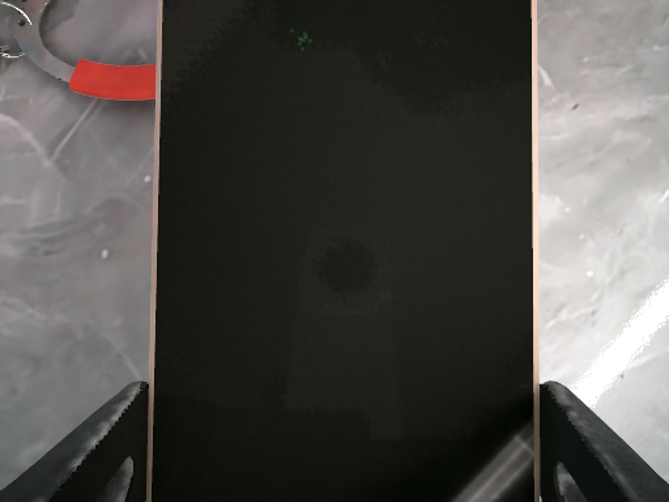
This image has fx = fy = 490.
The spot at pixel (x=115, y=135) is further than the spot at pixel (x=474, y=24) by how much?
13.5 cm
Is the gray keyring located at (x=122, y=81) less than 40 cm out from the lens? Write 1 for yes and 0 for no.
1
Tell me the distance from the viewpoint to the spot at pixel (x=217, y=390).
9.5 cm
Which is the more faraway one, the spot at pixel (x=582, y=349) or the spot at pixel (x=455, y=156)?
The spot at pixel (x=582, y=349)
